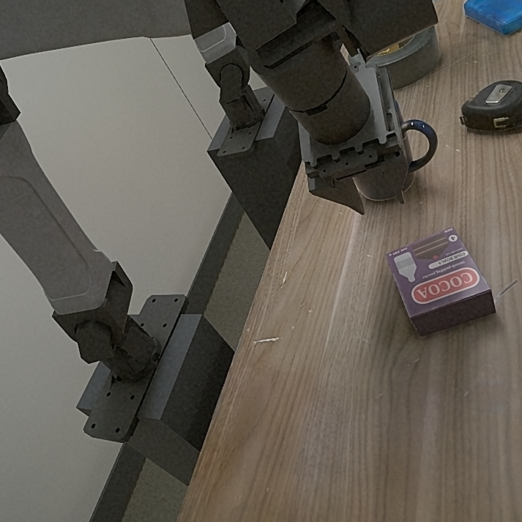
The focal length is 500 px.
Grasp planning: width of the purple package @ <427, 287>, in mm? Answer: 73 mm.
Taking depth into account, what's the distance between the black tape measure @ <504, 100> and the blue block @ <501, 16>, in mm? Answer: 234 mm.
